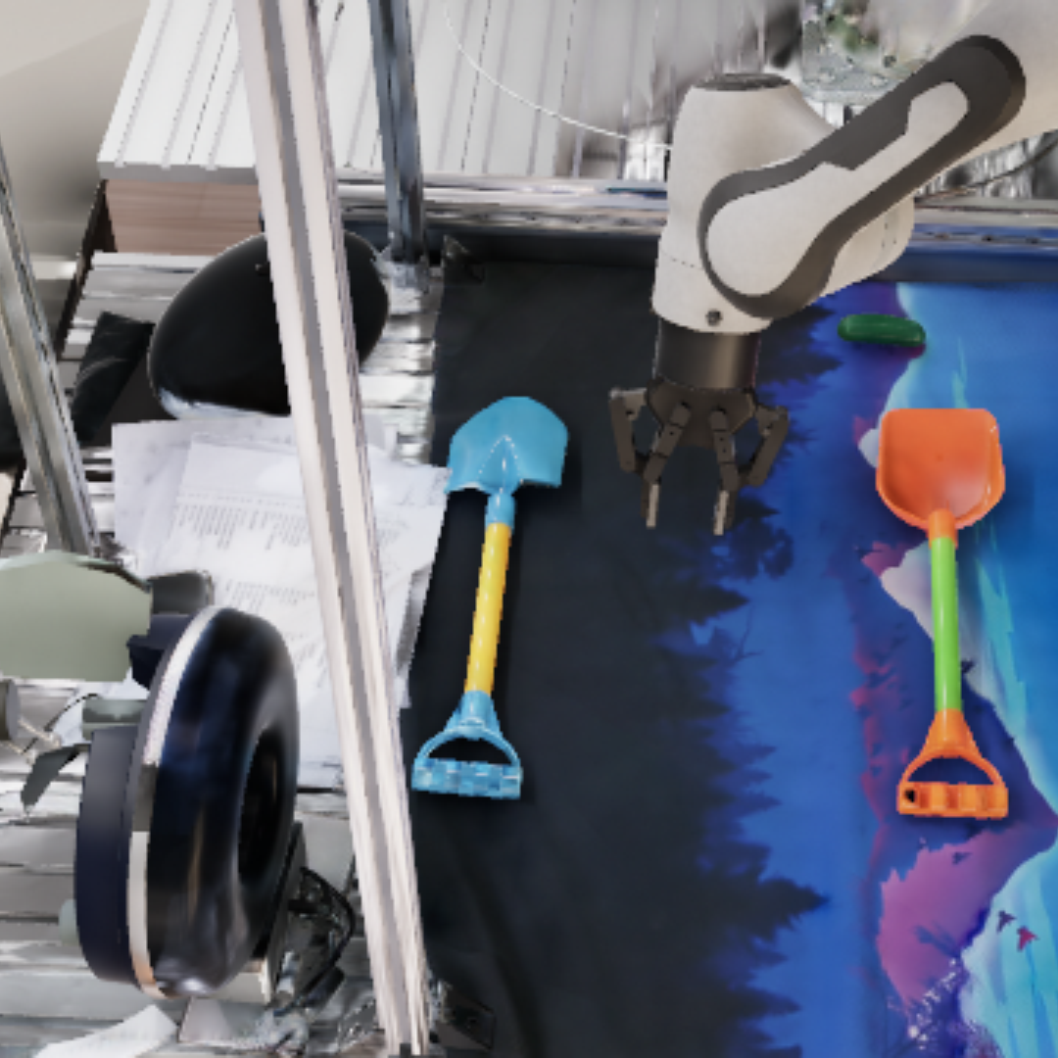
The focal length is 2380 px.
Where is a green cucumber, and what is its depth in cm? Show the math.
Location: (880, 327)
Opposite edges: (838, 325), (925, 333)
Span in the image = √((925 - 838)² + (333 - 325)²) = 87 px
Real span ≈ 7.5 cm
Depth = focal length × real span / span in the image = 2380 × 7.5 / 87 = 205.2 cm
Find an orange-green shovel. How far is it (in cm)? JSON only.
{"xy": [956, 483], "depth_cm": 191.8}
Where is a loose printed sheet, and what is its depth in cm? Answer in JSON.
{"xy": [157, 459], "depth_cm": 190.5}
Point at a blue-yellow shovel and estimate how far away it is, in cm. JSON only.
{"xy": [498, 430], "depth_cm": 193.5}
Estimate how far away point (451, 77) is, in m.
2.179
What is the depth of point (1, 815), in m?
1.677
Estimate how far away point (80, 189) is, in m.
2.188
